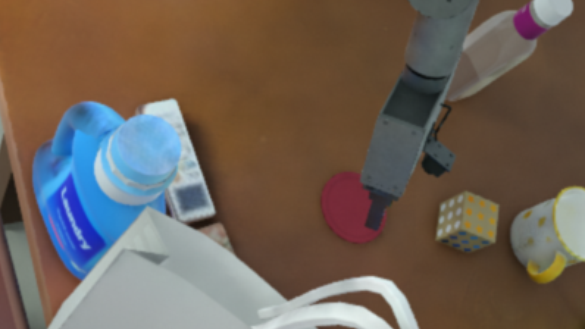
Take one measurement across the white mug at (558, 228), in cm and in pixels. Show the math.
Real span ≈ 8.7 cm
Opposite edges: (545, 201), (576, 262)
Span in pixels = sqrt((576 - 545)^2 + (262 - 201)^2) = 68 px
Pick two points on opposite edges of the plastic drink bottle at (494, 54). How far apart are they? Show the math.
Real span ≈ 6.8 cm
Opposite edges: (476, 28), (506, 71)
Span in pixels = sqrt((506 - 476)^2 + (71 - 28)^2) = 52 px
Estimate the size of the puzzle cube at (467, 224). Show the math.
Real span ≈ 7.7 cm
Opposite edges: (464, 250), (471, 192)
Span in pixels = sqrt((471 - 464)^2 + (250 - 192)^2) = 58 px
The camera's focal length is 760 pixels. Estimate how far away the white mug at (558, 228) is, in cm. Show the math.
Depth = focal length * real span / span in pixels = 760 * 8.7 / 68 = 97.2 cm
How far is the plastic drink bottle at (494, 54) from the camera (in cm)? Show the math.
Depth = focal length * real span / span in pixels = 760 * 6.8 / 52 = 99.4 cm
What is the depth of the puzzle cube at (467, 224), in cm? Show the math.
Depth = focal length * real span / span in pixels = 760 * 7.7 / 58 = 100.9 cm
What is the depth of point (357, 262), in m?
0.90
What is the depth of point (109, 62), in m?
0.83
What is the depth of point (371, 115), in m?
0.96
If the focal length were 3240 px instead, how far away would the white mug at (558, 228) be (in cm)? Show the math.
Depth = focal length * real span / span in pixels = 3240 * 8.7 / 68 = 414.5 cm
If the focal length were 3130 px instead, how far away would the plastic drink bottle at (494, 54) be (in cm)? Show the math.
Depth = focal length * real span / span in pixels = 3130 * 6.8 / 52 = 409.3 cm
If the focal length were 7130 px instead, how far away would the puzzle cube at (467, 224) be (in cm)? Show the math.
Depth = focal length * real span / span in pixels = 7130 * 7.7 / 58 = 946.6 cm
